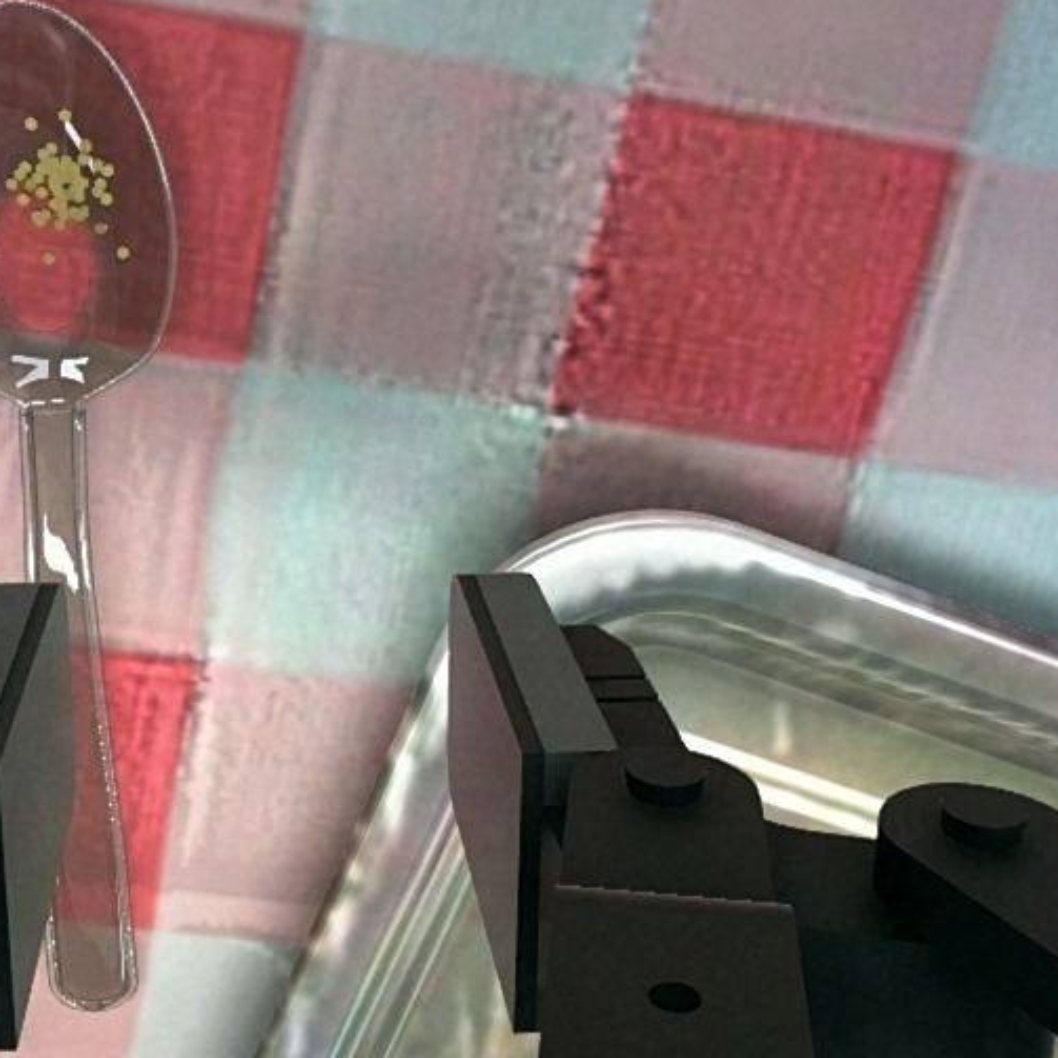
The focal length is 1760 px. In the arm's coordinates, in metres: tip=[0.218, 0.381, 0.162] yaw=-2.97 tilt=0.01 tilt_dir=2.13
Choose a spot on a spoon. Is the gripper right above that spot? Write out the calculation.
Spoon: at (68, 118)
Spot straight below the gripper: (253, 445)
Offset right in the picture: about -0.020 m
Offset up in the picture: about 0.042 m
Picture right, in the arm's axes = (cos(yaw), sin(yaw)) = (cos(-2.97), sin(-2.97)) = (-0.985, -0.171)
Picture up, in the arm's axes = (-sin(yaw), cos(yaw)) = (0.171, -0.985)
Move = offset right * picture right + offset up * picture up = -0.020 * (-0.985, -0.171) + 0.042 * (0.171, -0.985) = (0.027, -0.038) m
New position = tip + move = (0.218, 0.381) + (0.027, -0.038) = (0.245, 0.343) m
Distance to move = sqrt(0.027^2 + (-0.038)^2) = 0.047 m
Lined up (within 0.02 m)? 0.047 >= 0.02, so no
